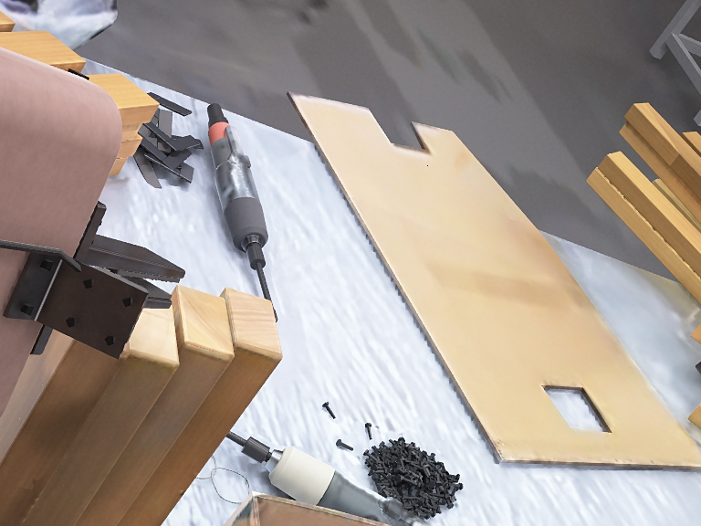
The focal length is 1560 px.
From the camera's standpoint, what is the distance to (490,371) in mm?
1764

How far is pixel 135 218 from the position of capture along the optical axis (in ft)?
5.399

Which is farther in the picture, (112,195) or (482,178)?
(482,178)

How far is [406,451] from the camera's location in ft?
5.109

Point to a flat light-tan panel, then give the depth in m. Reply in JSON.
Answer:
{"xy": [485, 286], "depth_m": 1.902}

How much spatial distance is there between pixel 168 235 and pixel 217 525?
0.397 metres

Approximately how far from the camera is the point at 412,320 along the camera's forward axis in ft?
5.830

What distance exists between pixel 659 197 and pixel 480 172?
0.999 feet

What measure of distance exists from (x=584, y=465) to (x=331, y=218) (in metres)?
0.415

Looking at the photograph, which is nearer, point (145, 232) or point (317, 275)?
point (145, 232)

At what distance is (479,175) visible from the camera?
212.2 cm

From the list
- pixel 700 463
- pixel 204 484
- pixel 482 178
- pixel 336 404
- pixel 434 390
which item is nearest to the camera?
pixel 204 484

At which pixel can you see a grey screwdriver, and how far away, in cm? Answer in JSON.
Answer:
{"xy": [244, 193], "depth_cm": 171.4}

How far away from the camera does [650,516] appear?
68.01 inches

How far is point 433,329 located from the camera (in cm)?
176.7

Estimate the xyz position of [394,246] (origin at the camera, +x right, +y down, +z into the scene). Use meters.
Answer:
(0.053, -0.020, 1.862)

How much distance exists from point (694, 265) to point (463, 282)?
475mm

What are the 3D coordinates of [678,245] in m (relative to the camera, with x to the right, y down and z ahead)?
(0.467, -0.025, 2.216)

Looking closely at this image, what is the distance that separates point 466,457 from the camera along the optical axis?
1631mm
